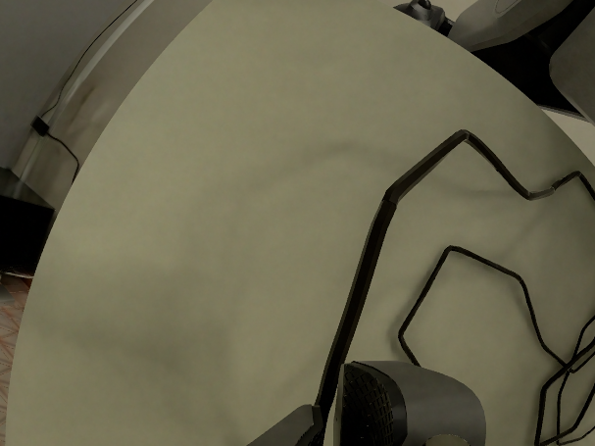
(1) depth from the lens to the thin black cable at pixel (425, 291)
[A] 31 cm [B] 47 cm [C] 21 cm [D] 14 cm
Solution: [D] 14 cm
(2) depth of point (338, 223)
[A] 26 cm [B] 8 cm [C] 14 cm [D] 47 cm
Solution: [C] 14 cm
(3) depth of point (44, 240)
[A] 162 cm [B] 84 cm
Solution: [B] 84 cm
